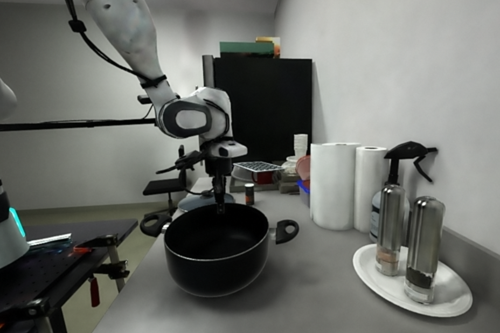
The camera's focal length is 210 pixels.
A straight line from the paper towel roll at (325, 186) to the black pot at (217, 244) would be 38.5 cm long.
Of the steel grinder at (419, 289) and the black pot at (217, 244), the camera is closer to the steel grinder.
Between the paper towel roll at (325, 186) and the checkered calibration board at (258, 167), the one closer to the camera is the paper towel roll.
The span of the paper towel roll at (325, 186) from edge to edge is 15.0 cm.
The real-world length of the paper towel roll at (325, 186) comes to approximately 29.6 cm.
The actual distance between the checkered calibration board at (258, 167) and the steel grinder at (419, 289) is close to 88.0 cm.
